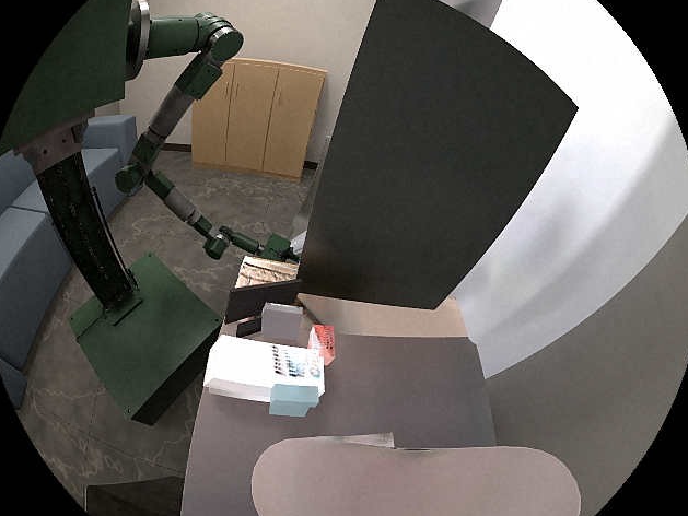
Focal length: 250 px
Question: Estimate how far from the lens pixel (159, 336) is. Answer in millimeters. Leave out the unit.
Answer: 671

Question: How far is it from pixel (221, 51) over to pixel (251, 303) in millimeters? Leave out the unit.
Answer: 532

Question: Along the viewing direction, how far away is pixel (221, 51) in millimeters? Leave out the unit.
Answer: 357

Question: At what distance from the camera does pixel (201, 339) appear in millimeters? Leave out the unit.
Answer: 727

